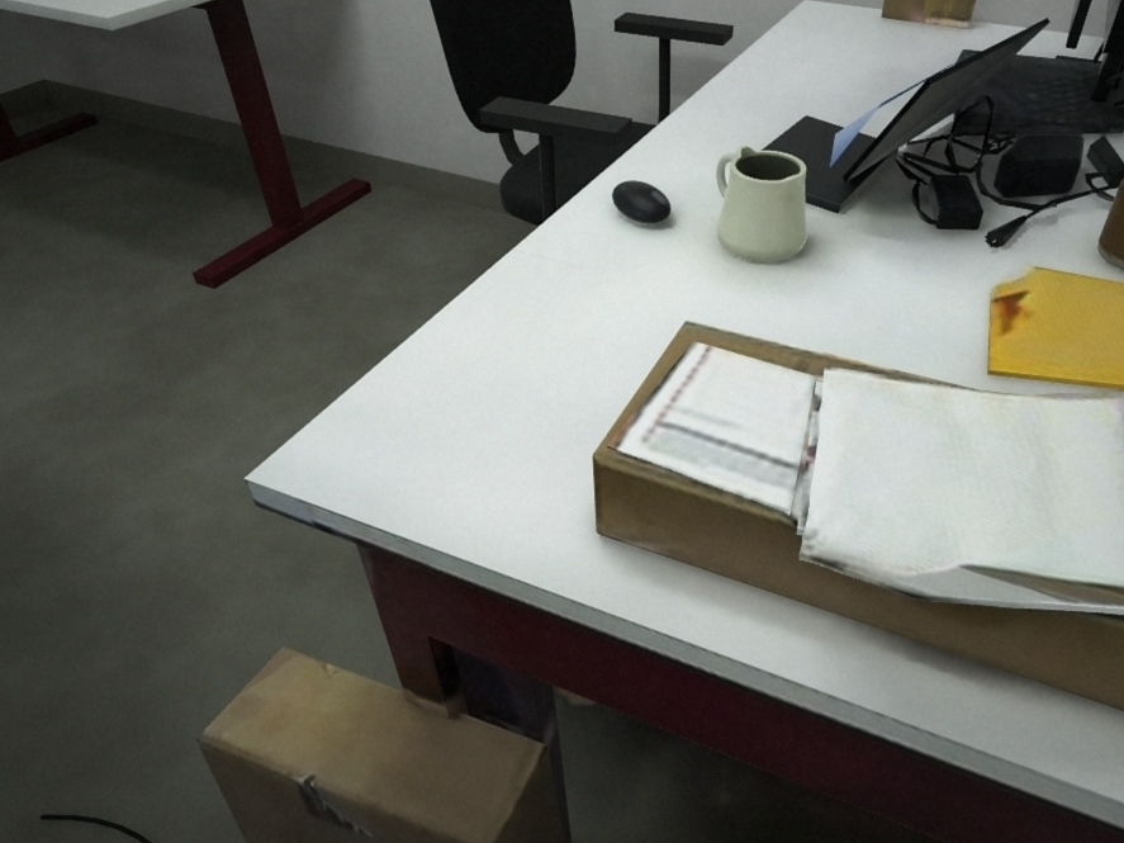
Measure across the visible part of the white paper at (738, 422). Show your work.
Actual span ≈ 11.8 cm
Edges: (652, 390), (801, 446)
Apparent span = √((801 − 652)² + (446 − 390)²) = 159 px
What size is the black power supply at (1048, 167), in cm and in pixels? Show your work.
Actual span ≈ 10.0 cm
Edges: (997, 167), (1080, 167)
Apparent span = 1080 − 997 = 83 px
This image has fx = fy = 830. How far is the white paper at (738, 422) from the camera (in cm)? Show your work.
Depth = focal length × actual span ÷ apparent span = 830 × 11.8 ÷ 159 = 61.6 cm
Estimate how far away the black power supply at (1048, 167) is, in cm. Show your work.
Depth = focal length × actual span ÷ apparent span = 830 × 10.0 ÷ 83 = 100.0 cm
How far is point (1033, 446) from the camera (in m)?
0.563
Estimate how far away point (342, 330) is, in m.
2.108
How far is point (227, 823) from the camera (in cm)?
117.5
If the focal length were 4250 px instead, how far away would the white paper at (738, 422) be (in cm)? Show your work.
Depth = focal length × actual span ÷ apparent span = 4250 × 11.8 ÷ 159 = 315.4 cm
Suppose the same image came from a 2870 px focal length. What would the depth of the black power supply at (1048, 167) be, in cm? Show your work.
Depth = focal length × actual span ÷ apparent span = 2870 × 10.0 ÷ 83 = 345.8 cm
